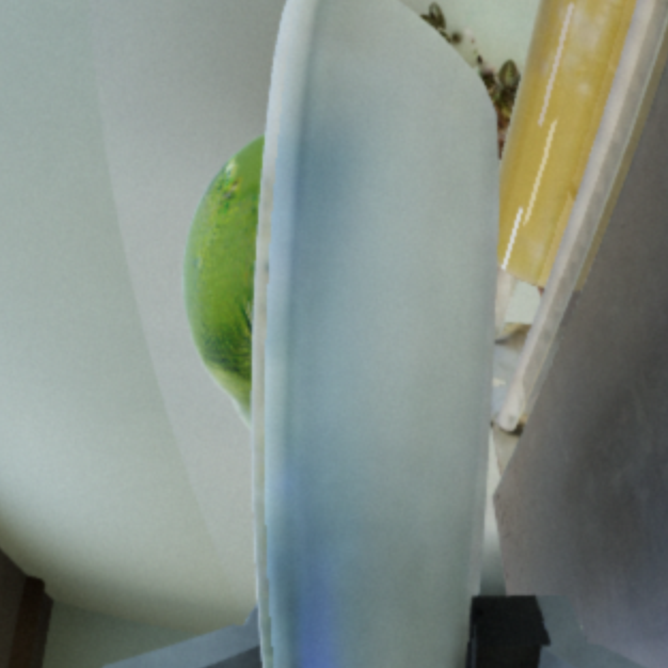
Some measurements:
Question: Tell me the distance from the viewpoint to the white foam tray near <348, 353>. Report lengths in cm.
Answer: 5.0

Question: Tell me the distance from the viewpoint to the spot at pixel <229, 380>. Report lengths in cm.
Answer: 8.7

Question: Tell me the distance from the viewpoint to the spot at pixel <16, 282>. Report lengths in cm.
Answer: 123.4

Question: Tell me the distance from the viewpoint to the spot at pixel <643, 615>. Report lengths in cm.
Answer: 17.5

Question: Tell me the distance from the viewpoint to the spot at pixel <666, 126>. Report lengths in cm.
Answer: 17.9

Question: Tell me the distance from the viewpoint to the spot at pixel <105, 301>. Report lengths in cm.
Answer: 123.6

